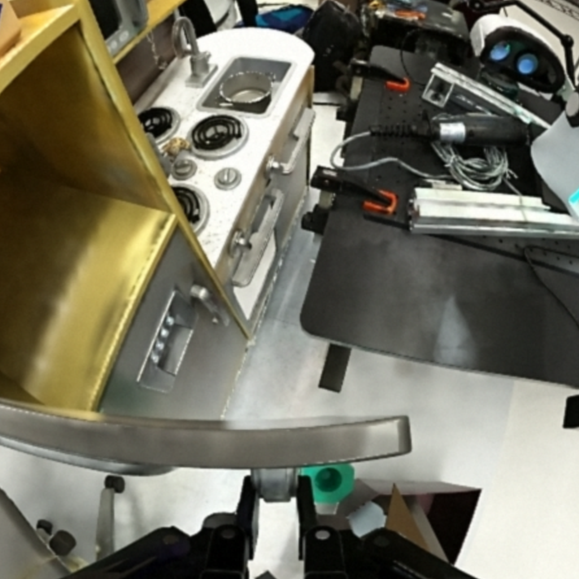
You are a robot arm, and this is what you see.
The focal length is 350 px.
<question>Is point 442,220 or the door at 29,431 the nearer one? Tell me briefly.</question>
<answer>The door at 29,431 is closest.</answer>
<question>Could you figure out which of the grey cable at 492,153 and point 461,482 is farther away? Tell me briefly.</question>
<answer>Point 461,482 sits farther back.</answer>
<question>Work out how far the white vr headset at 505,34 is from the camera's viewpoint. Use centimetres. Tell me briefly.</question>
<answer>I'd say 36.3 centimetres.</answer>
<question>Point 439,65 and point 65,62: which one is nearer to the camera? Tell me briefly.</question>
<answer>Point 65,62.</answer>
